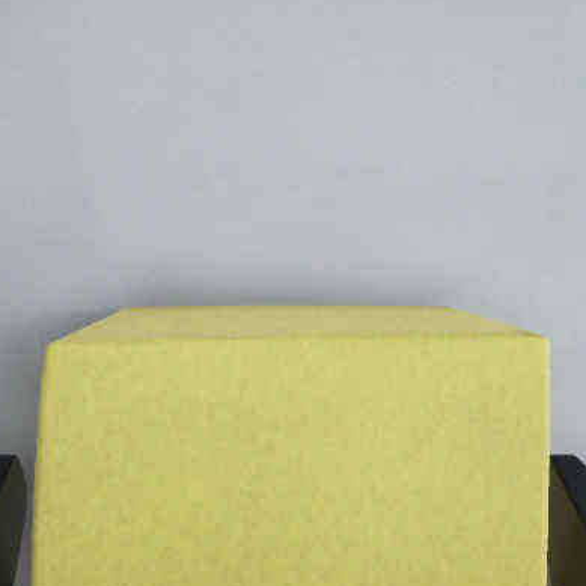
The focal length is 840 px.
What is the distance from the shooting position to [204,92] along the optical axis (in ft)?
0.501

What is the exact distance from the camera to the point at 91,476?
0.318 feet

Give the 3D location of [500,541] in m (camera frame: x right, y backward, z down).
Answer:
(0.024, -0.098, 0.029)

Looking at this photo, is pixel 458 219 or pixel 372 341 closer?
pixel 372 341

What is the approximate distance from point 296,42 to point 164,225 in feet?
0.132

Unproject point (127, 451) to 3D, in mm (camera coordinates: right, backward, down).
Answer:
(-19, -97, 18)

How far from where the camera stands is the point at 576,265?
0.511 feet

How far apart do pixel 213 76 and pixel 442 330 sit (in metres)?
0.073

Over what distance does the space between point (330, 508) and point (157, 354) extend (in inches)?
1.06

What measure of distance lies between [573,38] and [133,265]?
8.9cm

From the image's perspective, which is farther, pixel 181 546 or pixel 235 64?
pixel 235 64

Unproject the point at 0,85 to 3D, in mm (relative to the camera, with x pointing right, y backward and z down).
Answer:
(-52, -152, -37)

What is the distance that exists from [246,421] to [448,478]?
0.080 feet

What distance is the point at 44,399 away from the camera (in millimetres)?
97

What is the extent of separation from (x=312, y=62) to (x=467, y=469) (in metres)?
0.084

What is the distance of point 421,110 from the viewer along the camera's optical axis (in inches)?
6.05

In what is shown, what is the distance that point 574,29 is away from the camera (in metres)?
0.153

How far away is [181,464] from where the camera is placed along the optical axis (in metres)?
0.097

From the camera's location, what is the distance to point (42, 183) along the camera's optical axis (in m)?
0.153

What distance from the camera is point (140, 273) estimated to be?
15.4 centimetres
